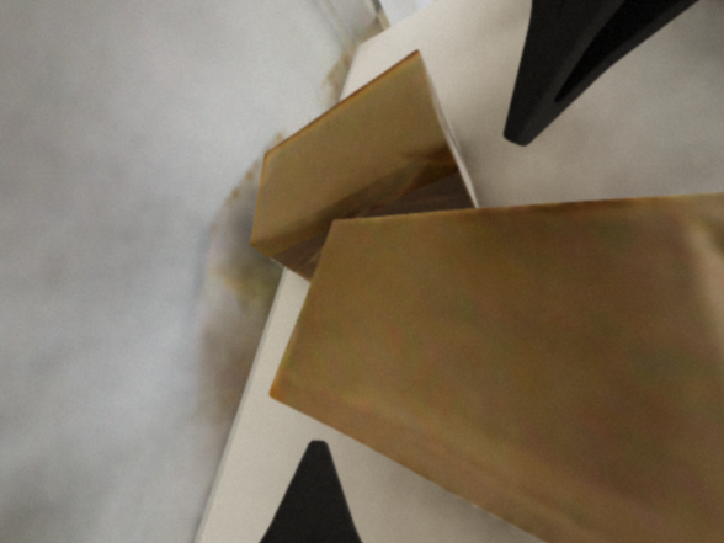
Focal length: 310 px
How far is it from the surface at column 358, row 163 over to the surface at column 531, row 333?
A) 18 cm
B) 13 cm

B

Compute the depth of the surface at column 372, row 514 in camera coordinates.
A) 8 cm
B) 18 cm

B

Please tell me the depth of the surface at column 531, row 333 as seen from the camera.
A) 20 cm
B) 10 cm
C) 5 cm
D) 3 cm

B

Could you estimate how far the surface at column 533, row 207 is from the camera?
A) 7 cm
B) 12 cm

B

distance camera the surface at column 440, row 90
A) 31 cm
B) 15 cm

A

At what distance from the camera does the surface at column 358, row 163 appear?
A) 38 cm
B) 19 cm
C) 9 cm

B

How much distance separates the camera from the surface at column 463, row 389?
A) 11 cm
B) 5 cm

A

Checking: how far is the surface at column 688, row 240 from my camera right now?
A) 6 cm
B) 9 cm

B

